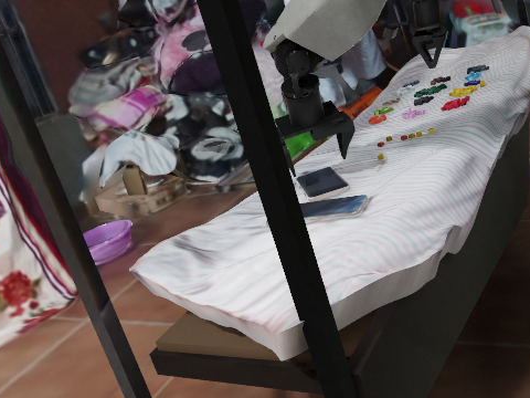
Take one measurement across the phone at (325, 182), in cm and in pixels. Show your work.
Physical span ≈ 7.6 cm
Edges: (301, 191), (342, 177)
Apparent span = √((342 - 301)² + (191 - 177)²) = 43 px
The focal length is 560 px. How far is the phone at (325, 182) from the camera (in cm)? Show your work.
Distance = focal length × physical span / apparent span = 560 × 7.6 / 43 = 99.0 cm
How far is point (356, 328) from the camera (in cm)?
66.9
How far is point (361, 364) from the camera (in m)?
0.601
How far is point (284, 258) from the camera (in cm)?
53.9
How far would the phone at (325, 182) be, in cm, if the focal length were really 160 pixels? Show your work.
Distance = focal length × physical span / apparent span = 160 × 7.6 / 43 = 28.3 cm
